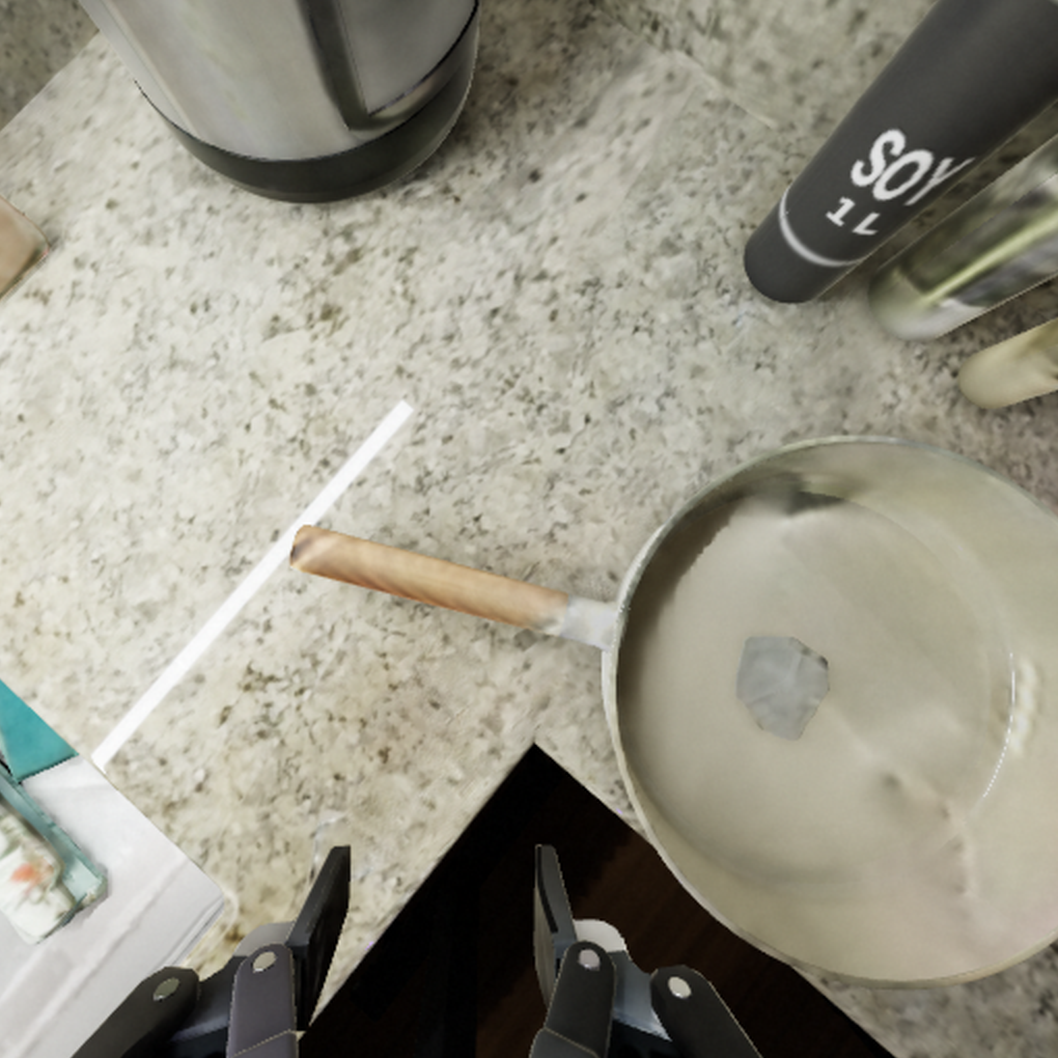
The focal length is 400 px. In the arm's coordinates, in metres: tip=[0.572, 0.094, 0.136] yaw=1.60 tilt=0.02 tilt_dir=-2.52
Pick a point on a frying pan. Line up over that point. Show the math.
Frying pan: pixel (973, 629)
Where the gripper would land: (460, 725)
Offset right in the picture ~ 0.341 m
Offset up in the picture ~ 0.064 m
Picture right, in the arm's axes = (cos(yaw), sin(yaw)) = (cos(1.60), sin(1.60)) = (-0.029, 1.000)
Picture up, in the arm's axes = (-sin(yaw), cos(yaw)) = (-1.000, -0.029)
Move = offset right * picture right + offset up * picture up = 0.341 * (-0.029, 1.000) + 0.064 * (-1.000, -0.029) = (-0.074, 0.339) m
Target = tip + move = (0.572, 0.094) + (-0.074, 0.339) = (0.498, 0.433) m
Distance to move = sqrt((-0.074)**2 + 0.339**2) = 0.347 m
Lined up before the move (within 0.02 m)? 0.347 >= 0.02, so no
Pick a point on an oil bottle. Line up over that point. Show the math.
Oil bottle: pixel (1021, 218)
Where the gripper would land: (460, 725)
Offset right in the picture ~ 0.297 m
Offset up in the picture ~ 0.287 m
Picture right, in the arm's axes = (cos(yaw), sin(yaw)) = (cos(1.60), sin(1.60)) = (-0.029, 1.000)
Picture up, in the arm's axes = (-sin(yaw), cos(yaw)) = (-1.000, -0.029)
Move = offset right * picture right + offset up * picture up = 0.297 * (-0.029, 1.000) + 0.287 * (-1.000, -0.029) = (-0.296, 0.289) m
Target = tip + move = (0.572, 0.094) + (-0.296, 0.289) = (0.276, 0.383) m
Distance to move = sqrt((-0.296)**2 + 0.289**2) = 0.414 m
Lined up before the move (within 0.02 m)? 0.414 >= 0.02, so no
